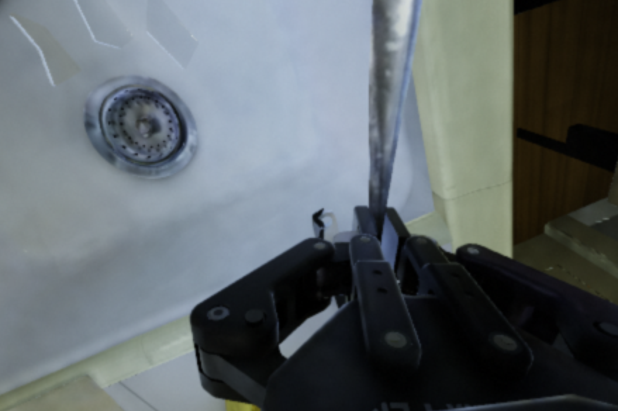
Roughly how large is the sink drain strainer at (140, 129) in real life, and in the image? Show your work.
Real span ≈ 8.7 cm
Endpoints: (140, 84), (140, 164)
Span in the image = 164 - 84 = 80 px
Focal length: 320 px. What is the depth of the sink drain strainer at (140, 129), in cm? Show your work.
Depth = focal length * real span / span in the image = 320 * 8.7 / 80 = 34.8 cm
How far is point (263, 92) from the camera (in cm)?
35.9
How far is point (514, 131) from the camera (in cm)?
131.5
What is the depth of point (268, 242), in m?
0.32
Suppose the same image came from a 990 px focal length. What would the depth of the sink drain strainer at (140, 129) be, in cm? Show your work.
Depth = focal length * real span / span in the image = 990 * 8.7 / 80 = 107.7 cm
